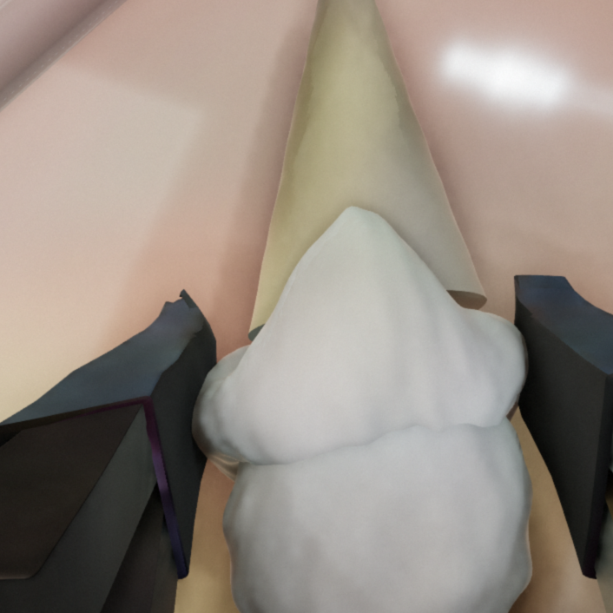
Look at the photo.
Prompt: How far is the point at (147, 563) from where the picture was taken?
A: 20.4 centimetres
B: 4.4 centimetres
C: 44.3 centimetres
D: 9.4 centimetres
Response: D

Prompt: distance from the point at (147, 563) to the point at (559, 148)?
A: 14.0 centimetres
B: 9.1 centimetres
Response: B

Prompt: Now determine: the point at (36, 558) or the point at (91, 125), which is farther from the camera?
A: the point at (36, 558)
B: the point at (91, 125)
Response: B

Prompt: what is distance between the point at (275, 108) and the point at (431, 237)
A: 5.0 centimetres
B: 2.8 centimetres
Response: A

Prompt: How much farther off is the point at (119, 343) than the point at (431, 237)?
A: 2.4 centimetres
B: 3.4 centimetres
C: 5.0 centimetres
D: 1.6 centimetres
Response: B

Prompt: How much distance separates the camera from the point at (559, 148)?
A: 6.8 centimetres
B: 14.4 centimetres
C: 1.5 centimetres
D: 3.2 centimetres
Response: B

